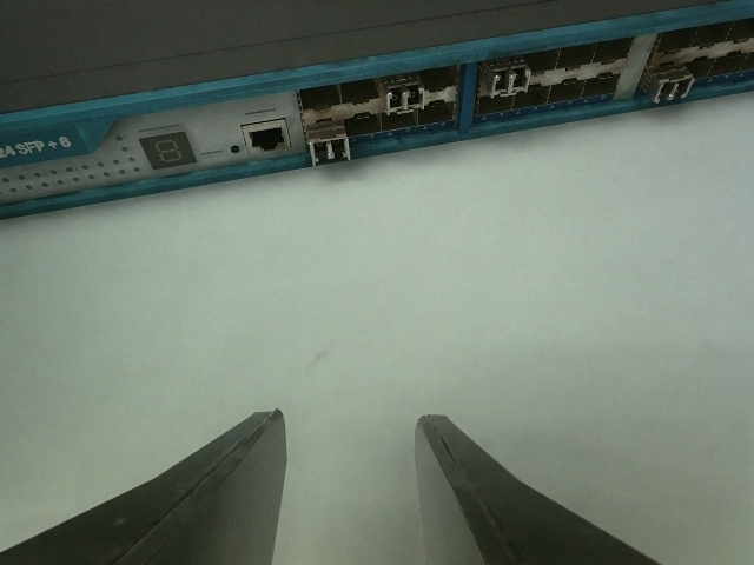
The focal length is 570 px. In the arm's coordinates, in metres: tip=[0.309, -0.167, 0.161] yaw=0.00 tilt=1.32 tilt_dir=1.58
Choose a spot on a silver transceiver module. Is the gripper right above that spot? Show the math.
Silver transceiver module: at (329, 137)
Spot straight below the gripper: (366, 497)
Gap right in the picture ≈ -0.014 m
Gap up in the picture ≈ 0.120 m
Picture right, in the arm's axes = (cos(yaw), sin(yaw)) = (cos(0.00), sin(0.00)) = (1.000, 0.000)
Picture up, in the arm's axes = (-sin(yaw), cos(yaw)) = (0.000, 1.000)
Move = gap right × picture right + gap up × picture up = -0.014 × (1.000, 0.000) + 0.120 × (0.000, 1.000) = (-0.014, 0.120) m
Target = tip + move = (0.309, -0.167) + (-0.014, 0.120) = (0.295, -0.047) m
Distance to move = √((-0.014)² + 0.120²) = 0.121 m
Lined up (within 0.02 m)? 0.121 ≥ 0.02, so no
